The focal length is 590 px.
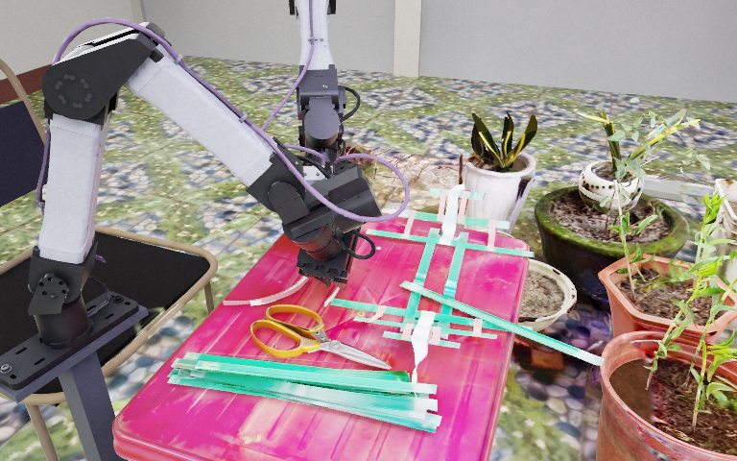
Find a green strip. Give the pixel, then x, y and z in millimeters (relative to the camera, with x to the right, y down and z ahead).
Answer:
(316, 391), at (-66, 203, 752)

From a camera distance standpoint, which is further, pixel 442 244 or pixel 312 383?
pixel 442 244

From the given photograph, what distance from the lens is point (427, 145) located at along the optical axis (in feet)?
9.448

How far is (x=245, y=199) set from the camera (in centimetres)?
237.8

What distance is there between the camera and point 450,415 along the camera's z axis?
74.1cm

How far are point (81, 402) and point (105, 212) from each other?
1565mm

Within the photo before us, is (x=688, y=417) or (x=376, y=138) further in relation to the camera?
(x=376, y=138)

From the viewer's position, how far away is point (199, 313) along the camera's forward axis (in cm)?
172.0

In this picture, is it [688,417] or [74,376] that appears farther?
[688,417]

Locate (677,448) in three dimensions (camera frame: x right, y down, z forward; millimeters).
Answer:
(523, 369, 1005)

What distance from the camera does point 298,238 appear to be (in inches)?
30.42

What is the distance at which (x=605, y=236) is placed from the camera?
167.4cm

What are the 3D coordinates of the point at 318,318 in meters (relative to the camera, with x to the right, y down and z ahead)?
(-0.075, 0.131, 0.886)

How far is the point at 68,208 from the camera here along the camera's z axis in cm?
72.0

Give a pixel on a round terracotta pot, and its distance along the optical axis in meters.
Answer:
(653, 419), 1.135 meters

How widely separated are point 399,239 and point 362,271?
4.88 inches

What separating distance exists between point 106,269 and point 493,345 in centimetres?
88.5

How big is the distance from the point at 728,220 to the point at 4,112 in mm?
1764

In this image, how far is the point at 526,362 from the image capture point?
1.558 metres
